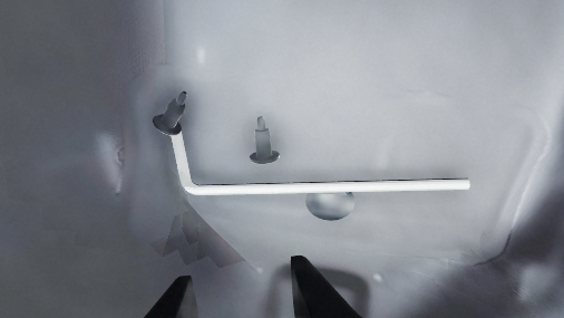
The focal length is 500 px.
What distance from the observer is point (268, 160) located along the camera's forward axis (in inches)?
7.29

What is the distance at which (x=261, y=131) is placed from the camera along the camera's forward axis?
0.185m

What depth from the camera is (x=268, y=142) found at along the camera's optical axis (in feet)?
0.611

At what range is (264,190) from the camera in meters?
0.200

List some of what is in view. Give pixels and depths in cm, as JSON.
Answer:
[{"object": "dark grey clip", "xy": [263, 134], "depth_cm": 18.5}]

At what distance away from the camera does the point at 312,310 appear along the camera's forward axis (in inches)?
3.17

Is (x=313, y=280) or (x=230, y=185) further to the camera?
(x=230, y=185)

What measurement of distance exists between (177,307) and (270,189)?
0.358ft

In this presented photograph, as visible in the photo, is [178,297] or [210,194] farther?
[210,194]

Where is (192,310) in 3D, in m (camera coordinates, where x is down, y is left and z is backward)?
(0.033, 0.020, -0.108)

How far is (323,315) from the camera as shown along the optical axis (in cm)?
7.8

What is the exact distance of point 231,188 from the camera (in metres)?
0.202

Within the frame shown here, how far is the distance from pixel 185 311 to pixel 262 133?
0.313ft

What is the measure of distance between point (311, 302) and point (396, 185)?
0.381 ft

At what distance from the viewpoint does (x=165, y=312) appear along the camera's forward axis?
0.090 m

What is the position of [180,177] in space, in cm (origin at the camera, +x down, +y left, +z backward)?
(0.8, 4.2, -20.3)

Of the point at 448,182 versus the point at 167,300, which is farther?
the point at 448,182

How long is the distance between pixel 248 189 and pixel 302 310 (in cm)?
11.3
